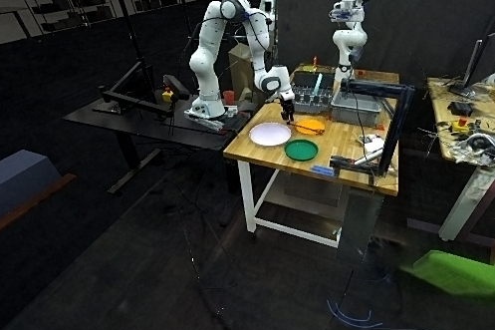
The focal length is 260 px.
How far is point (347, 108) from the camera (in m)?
1.563
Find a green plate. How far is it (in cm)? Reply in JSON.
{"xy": [292, 151], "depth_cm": 139.7}
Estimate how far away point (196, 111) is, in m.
1.599
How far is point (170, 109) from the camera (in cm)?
89.4
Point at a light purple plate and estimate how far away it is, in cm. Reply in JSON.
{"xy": [269, 131], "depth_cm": 155.9}
